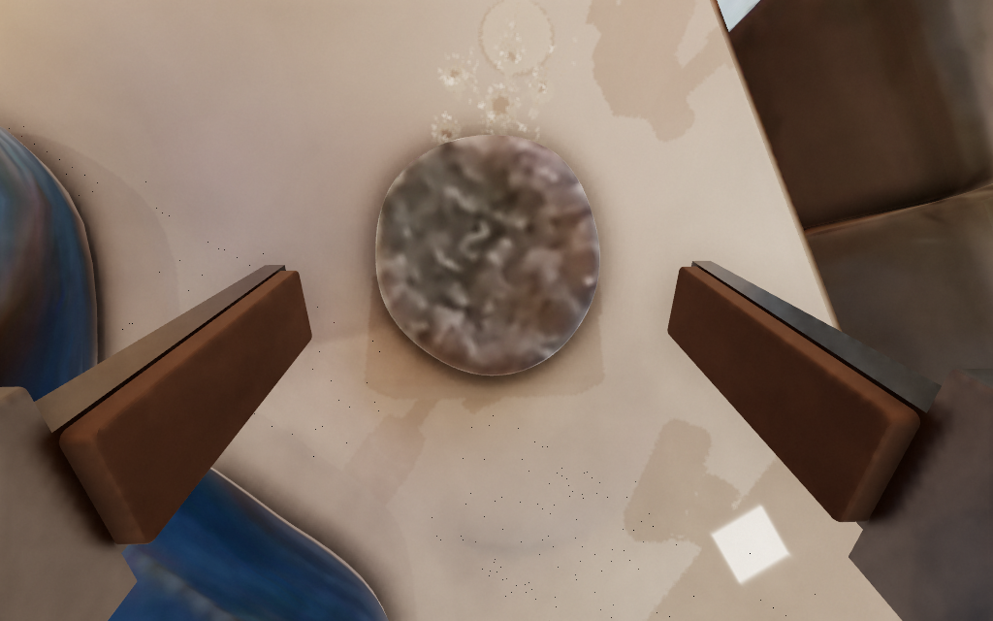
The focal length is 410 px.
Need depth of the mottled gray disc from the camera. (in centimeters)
11.0 centimetres
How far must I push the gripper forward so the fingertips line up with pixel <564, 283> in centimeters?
2.8 centimetres
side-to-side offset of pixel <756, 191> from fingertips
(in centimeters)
right: 8.0 centimetres
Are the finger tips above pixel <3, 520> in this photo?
yes
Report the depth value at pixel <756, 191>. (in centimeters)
12.1 centimetres
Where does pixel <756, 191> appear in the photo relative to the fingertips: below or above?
above
